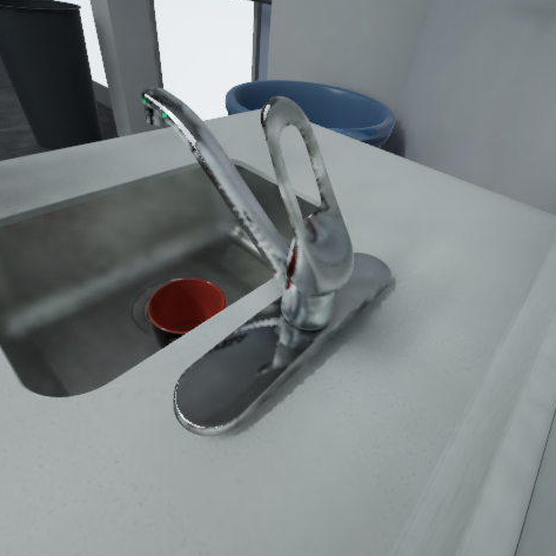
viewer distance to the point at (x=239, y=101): 110.7 cm
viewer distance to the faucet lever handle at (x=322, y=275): 22.7 cm
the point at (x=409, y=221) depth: 46.1 cm
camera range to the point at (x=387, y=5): 105.0 cm
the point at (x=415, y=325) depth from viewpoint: 32.1 cm
